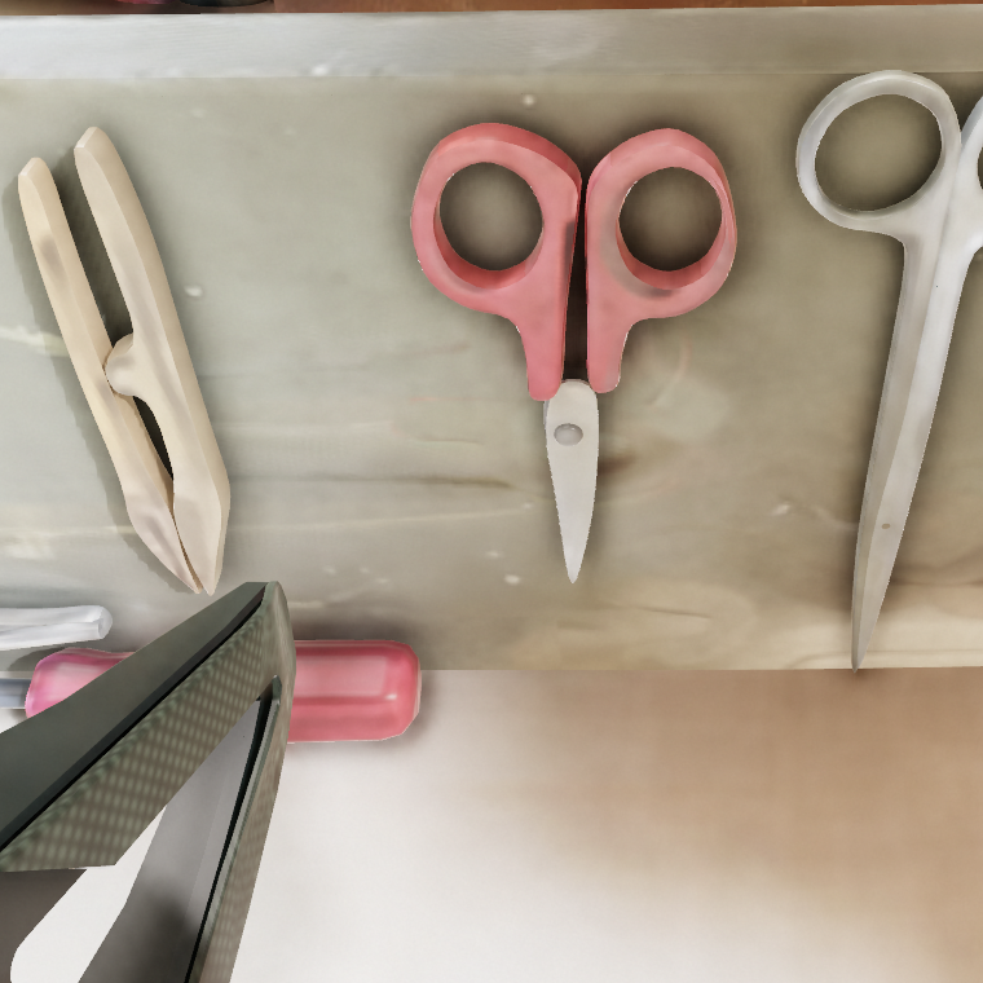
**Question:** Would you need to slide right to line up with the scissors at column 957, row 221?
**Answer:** Yes

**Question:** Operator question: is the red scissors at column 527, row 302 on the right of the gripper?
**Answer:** No

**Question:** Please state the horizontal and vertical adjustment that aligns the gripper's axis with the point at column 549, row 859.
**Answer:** 0.03 m to the left; 0.14 m down

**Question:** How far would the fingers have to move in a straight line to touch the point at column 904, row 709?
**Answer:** Approximately 0.19 m

